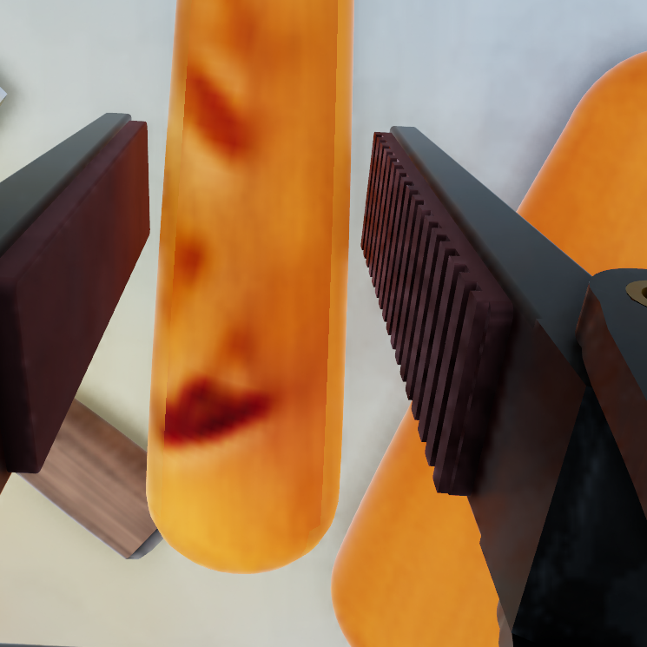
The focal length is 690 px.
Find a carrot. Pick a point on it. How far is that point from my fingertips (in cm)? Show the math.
Where the fingertips would meet: pixel (257, 185), depth: about 12.4 cm
Carrot: pixel (294, 16), depth: about 9.9 cm
Ahead = object depth - fingertip depth = 9.9 - 12.4 = -2.5 cm
Right of the fingertips: about 0.5 cm
Down from the fingertips: about -2.0 cm
Straight-line distance = sqrt(ahead^2 + right^2 + down^2) = sqrt((-2.5)^2 + 0.5^2 + (-2.0)^2) = 3.2 cm
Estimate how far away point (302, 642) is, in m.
0.232
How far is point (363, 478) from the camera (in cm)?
20.8
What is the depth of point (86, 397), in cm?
21.3
